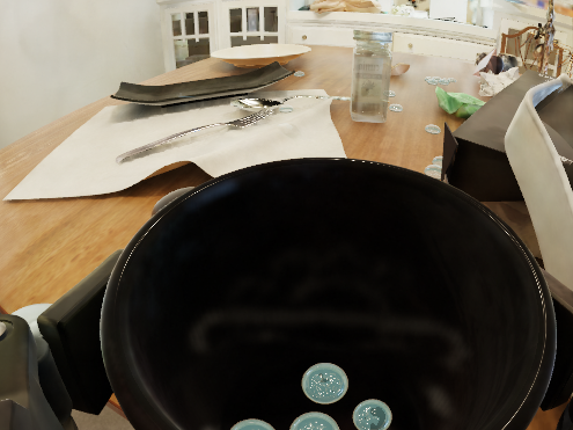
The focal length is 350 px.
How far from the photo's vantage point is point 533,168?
0.120 meters

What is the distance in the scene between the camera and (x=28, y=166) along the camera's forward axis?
327 millimetres

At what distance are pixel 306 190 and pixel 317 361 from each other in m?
0.083

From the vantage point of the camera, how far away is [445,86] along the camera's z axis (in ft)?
1.788

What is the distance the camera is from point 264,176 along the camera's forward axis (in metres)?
0.088

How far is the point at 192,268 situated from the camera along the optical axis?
83 mm

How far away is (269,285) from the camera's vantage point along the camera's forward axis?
0.109 m

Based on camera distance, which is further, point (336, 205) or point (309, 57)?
point (309, 57)

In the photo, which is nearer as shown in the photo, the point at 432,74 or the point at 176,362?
the point at 176,362

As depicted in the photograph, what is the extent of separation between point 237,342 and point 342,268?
4.4 cm

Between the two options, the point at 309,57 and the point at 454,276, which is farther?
the point at 309,57

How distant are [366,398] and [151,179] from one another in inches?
9.63

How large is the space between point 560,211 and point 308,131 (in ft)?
0.920

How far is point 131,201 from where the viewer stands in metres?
0.258

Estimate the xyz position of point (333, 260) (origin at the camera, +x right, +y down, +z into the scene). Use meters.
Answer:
(0.015, 0.014, 0.107)

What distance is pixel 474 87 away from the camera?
1.814 feet

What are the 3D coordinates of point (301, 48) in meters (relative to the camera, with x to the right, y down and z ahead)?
(0.031, -0.379, 0.724)
